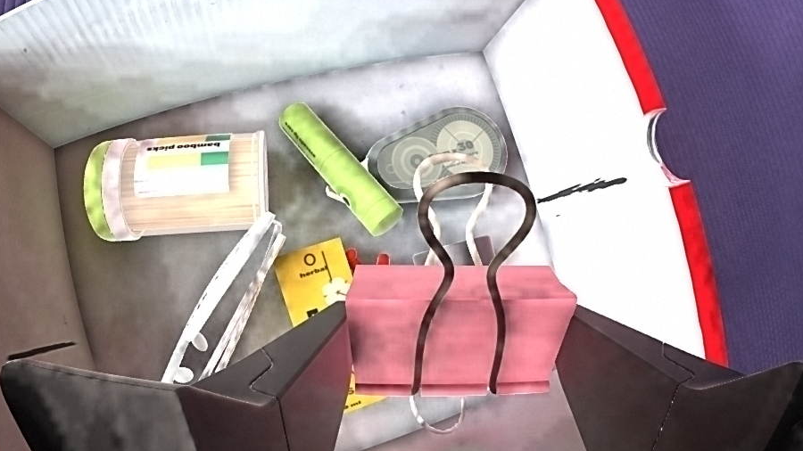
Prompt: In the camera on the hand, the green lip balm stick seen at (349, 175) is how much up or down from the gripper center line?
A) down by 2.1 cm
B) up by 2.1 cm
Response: B

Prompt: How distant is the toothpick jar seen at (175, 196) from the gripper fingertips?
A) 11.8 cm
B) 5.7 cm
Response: A

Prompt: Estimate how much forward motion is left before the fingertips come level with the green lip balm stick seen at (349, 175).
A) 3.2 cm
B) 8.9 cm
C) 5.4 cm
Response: B

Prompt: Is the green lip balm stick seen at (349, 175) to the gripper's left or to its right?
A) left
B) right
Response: A

